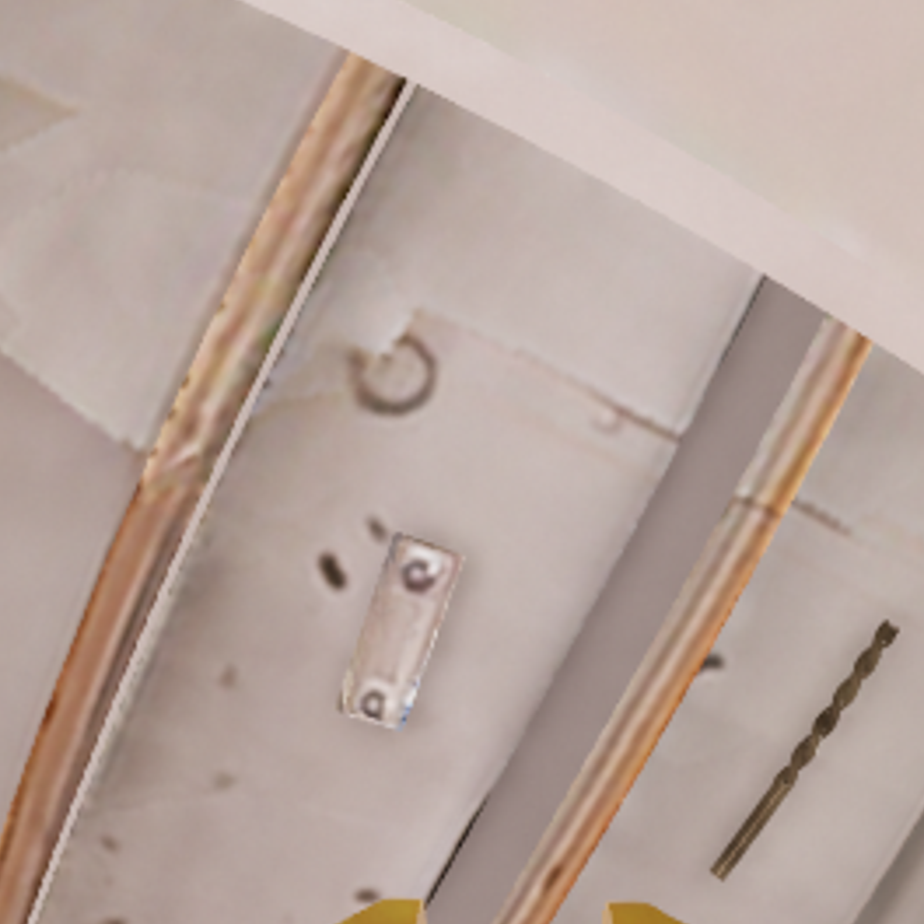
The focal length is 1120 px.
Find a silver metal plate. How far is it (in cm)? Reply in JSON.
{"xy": [369, 684], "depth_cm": 25.7}
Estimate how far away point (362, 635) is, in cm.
25.8
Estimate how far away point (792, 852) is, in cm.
29.1
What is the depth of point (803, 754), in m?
0.279
